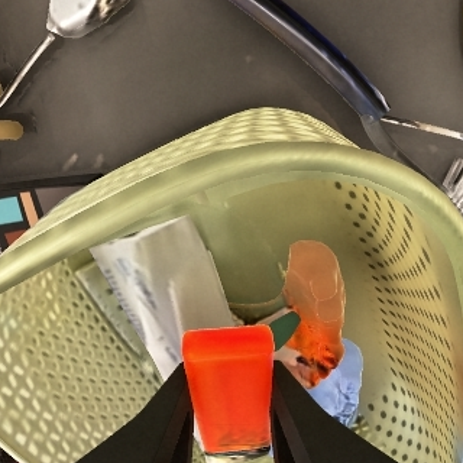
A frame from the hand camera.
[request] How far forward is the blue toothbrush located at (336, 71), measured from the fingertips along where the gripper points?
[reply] 34 mm
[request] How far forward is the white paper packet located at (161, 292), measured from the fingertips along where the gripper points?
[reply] 25 mm
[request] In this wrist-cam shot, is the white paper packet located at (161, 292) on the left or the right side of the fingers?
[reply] left
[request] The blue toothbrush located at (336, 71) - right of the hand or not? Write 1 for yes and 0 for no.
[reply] 1
